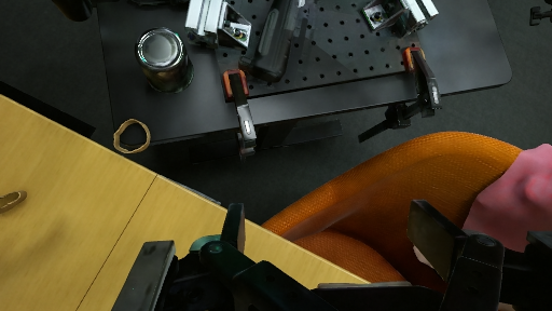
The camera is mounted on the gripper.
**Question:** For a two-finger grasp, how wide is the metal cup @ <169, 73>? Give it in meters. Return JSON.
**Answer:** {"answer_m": 0.06}

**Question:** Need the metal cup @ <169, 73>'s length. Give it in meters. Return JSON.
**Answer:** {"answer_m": 0.08}

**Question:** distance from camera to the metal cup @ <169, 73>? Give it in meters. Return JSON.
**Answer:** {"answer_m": 0.35}

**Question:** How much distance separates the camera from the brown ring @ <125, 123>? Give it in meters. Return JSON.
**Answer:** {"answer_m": 0.38}

